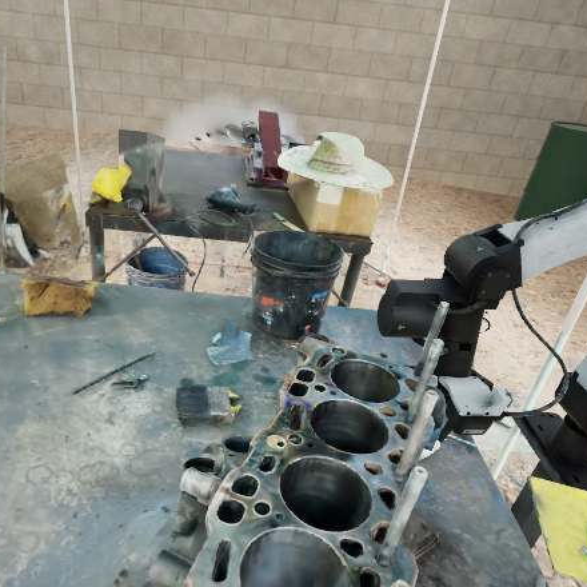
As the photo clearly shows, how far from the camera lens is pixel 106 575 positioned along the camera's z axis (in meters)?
0.524

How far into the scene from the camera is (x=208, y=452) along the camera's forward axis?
0.480 m

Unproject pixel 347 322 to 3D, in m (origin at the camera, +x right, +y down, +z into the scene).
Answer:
(0.120, 0.067, 1.135)

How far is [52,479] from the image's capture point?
0.624 meters

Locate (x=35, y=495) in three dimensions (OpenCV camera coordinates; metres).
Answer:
(-0.342, 0.267, 0.597)

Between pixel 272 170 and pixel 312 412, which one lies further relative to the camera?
pixel 272 170

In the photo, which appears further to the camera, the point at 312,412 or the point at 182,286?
the point at 182,286

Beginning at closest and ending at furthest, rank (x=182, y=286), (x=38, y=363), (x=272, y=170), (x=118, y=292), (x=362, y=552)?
1. (x=362, y=552)
2. (x=38, y=363)
3. (x=118, y=292)
4. (x=272, y=170)
5. (x=182, y=286)

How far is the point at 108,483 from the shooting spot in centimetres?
63.5

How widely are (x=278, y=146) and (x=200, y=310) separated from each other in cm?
142.9

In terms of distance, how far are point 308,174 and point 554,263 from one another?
1.150 meters

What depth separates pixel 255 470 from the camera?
396 mm

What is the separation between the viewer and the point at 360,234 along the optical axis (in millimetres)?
1691

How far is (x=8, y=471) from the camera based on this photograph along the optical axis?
622 millimetres

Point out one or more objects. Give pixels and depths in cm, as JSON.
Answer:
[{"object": "black bucket", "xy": [279, 292], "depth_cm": 96.4}, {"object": "jagged blue-grey scrap", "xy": [226, 348], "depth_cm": 96.1}, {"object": "grey engine cylinder block", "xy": [272, 584], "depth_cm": 38.4}, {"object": "dark red machine", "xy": [258, 179], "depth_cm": 207.9}, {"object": "cardboard box", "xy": [308, 194], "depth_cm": 171.4}]

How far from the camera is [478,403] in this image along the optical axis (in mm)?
605

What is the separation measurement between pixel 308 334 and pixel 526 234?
1.682ft

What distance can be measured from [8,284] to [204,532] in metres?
0.911
